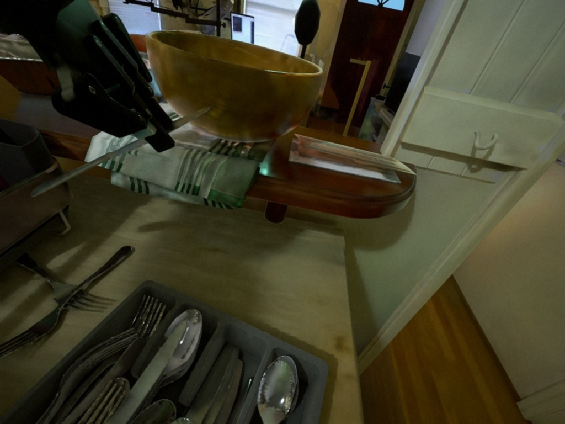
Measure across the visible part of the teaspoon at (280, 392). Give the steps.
Actual size ≈ 3.8 cm
Edges: (258, 390), (293, 394)
Apparent size = √((293 - 258)² + (394 - 390)²) = 35 px
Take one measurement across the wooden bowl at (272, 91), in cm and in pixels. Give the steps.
Actual size ≈ 23.4 cm
Edges: (151, 69), (310, 109)
Apparent size = √((310 - 151)² + (109 - 69)²) = 164 px
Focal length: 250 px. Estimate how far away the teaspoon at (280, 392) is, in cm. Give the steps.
Distance = focal length × actual size / apparent size = 250 × 3.8 / 35 = 27.1 cm
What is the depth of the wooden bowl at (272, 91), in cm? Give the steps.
Distance = focal length × actual size / apparent size = 250 × 23.4 / 164 = 35.7 cm
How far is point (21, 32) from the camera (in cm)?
15.4
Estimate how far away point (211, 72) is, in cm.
30.8
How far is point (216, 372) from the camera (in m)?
0.294
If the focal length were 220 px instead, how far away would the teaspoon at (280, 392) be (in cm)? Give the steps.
Distance = focal length × actual size / apparent size = 220 × 3.8 / 35 = 23.9 cm
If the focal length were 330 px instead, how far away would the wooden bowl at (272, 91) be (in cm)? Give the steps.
Distance = focal length × actual size / apparent size = 330 × 23.4 / 164 = 47.1 cm
